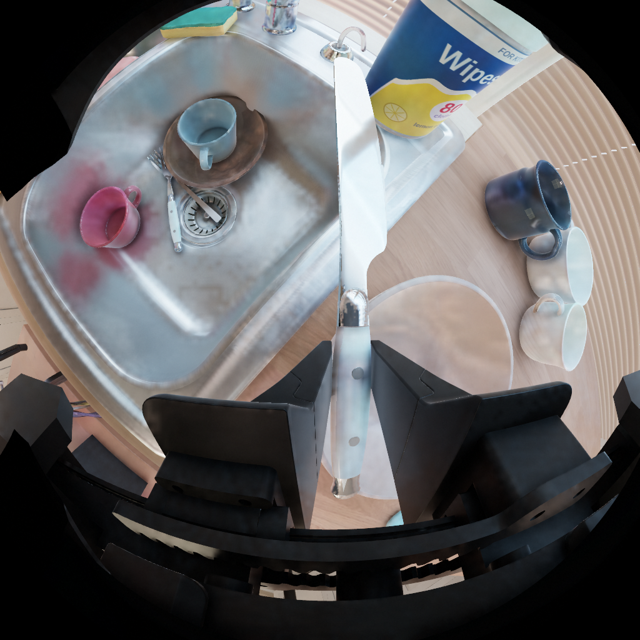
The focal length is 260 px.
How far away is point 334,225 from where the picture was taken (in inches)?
9.30

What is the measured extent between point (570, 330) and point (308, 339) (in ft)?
1.247

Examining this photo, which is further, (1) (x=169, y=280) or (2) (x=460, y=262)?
(1) (x=169, y=280)

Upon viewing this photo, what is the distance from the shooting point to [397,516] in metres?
0.283

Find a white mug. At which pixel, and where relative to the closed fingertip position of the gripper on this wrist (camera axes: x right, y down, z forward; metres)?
(550, 337), offset (0.278, 0.009, 0.124)

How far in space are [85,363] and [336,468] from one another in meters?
0.268

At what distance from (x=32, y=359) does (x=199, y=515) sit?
0.590 m

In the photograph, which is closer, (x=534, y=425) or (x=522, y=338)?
(x=534, y=425)

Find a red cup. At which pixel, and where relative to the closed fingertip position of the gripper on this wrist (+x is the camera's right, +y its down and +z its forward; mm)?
[110, 207], offset (-376, -210, 209)

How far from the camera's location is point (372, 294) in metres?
0.253

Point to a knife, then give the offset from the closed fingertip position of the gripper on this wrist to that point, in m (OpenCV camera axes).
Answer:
(348, 365), offset (-0.001, 0.003, -0.016)

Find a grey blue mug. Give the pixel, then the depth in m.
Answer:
[207,120], 0.321 m

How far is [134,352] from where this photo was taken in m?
0.247

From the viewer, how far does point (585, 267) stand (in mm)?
245

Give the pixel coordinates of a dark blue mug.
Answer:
[548,207]

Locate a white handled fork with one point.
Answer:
[175, 226]

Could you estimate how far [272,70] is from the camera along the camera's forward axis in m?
0.232

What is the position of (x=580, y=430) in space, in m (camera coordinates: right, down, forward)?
(0.711, 0.301, 0.405)

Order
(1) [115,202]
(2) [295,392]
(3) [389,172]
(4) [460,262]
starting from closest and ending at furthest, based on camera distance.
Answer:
1. (2) [295,392]
2. (3) [389,172]
3. (4) [460,262]
4. (1) [115,202]

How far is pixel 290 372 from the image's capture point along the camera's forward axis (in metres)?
0.077

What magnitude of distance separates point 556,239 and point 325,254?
0.934 feet

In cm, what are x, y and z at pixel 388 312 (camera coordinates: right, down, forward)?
(6.3, -0.7, 23.3)

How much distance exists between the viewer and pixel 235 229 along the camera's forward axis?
40.1 cm
